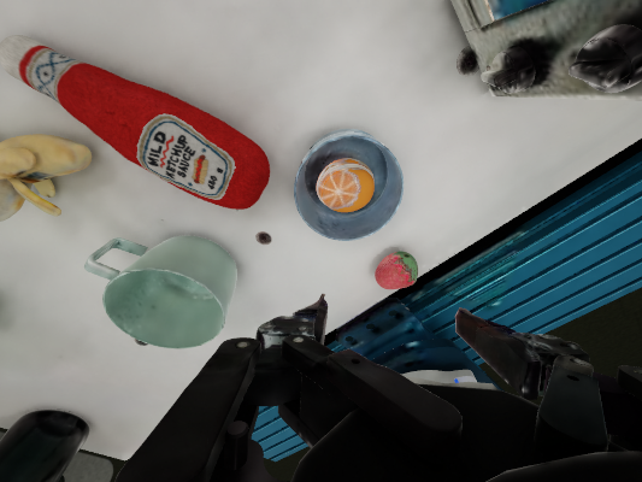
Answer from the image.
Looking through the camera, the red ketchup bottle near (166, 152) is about 23cm away.
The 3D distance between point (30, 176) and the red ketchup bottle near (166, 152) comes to 16cm.
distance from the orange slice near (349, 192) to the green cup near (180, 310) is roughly 29cm
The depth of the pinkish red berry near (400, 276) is 34cm.
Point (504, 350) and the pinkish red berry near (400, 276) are 22cm apart.
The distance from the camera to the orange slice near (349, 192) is 27cm.
